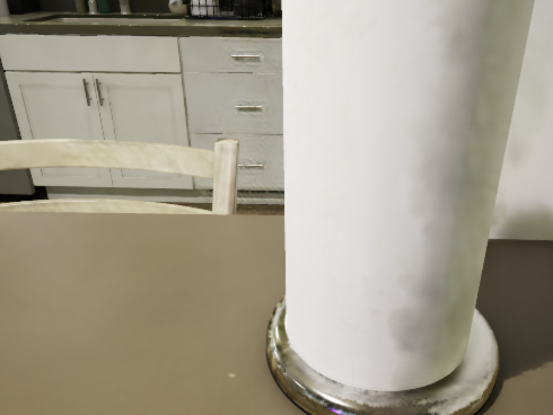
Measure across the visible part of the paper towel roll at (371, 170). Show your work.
Actual size ≈ 12.5 cm
Endpoints: (284, 170), (500, 170)
Apparent size = 500 - 284 = 216 px
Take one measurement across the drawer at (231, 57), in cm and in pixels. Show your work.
Actual size ≈ 15.3 cm
Endpoints: (231, 71), (232, 37)
Apparent size = sqrt((232 - 231)^2 + (71 - 37)^2) = 34 px
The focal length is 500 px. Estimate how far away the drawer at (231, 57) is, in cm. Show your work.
Depth = focal length * actual size / apparent size = 500 * 15.3 / 34 = 225.0 cm
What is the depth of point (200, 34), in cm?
226.5
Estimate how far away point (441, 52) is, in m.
0.233
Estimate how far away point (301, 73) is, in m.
0.267
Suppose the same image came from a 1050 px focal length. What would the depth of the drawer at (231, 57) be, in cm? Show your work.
Depth = focal length * actual size / apparent size = 1050 * 15.3 / 34 = 472.5 cm
